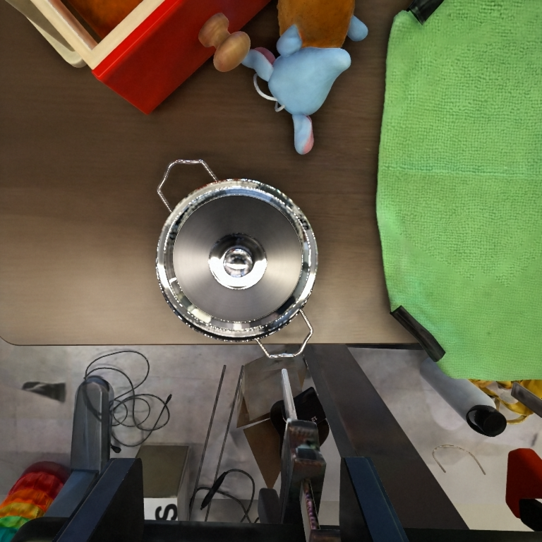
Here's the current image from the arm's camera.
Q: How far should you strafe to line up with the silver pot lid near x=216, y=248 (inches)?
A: left: 1.0
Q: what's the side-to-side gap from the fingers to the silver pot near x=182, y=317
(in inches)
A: left: 1.9
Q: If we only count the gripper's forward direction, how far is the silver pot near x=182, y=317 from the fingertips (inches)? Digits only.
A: 5.9
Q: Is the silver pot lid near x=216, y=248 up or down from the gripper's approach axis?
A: up
